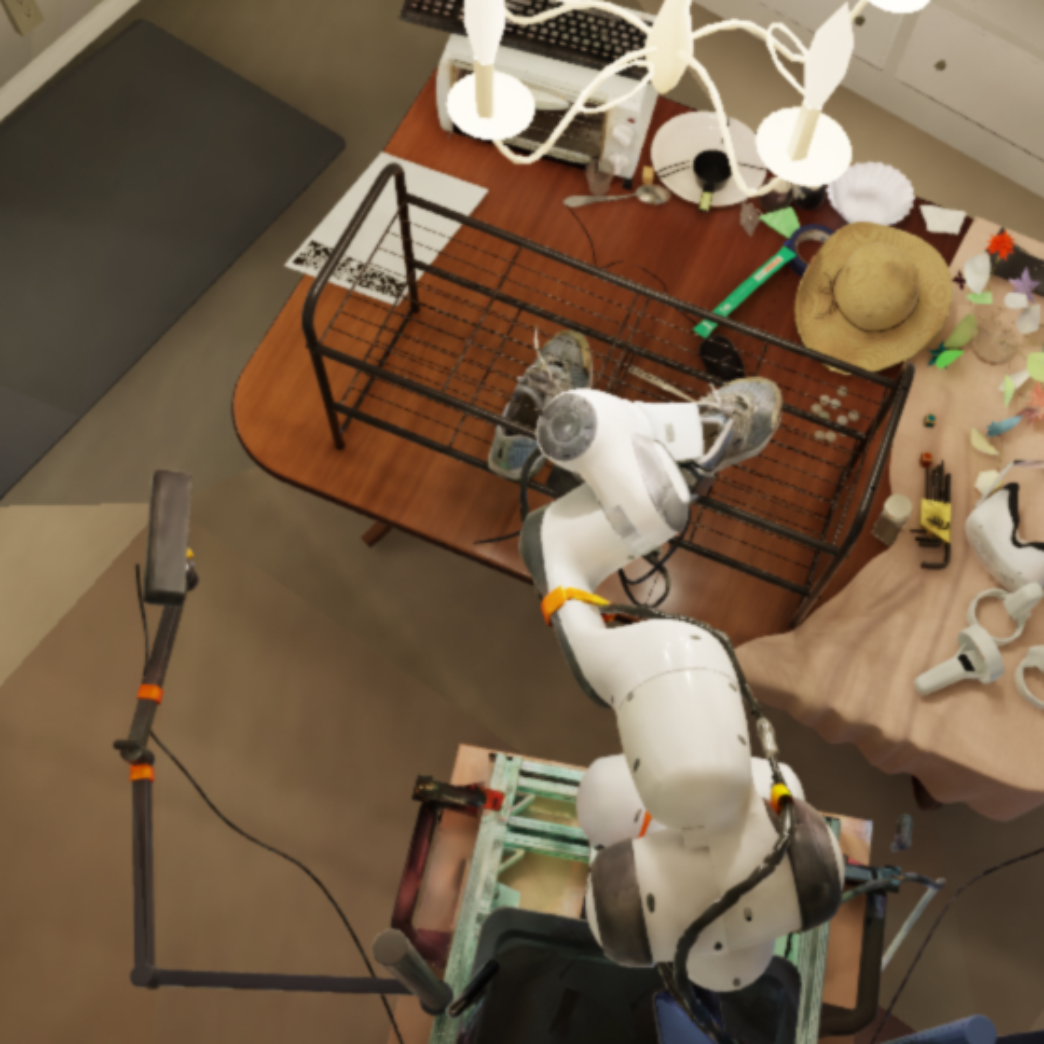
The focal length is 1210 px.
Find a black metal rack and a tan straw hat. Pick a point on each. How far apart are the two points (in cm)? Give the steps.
Black metal rack: pixel (310, 302), depth: about 159.2 cm
Tan straw hat: pixel (865, 319), depth: about 208.7 cm
Gap in the image plane: about 80.5 cm
Depth gap = 208.7 - 159.2 = 49.5 cm
Total distance = sqrt(gap in the image plane^2 + depth gap^2) = sqrt(80.5^2 + 49.5^2) = 94.5 cm
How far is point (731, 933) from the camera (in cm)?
97.7
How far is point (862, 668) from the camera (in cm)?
191.6
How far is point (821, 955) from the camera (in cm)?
162.7
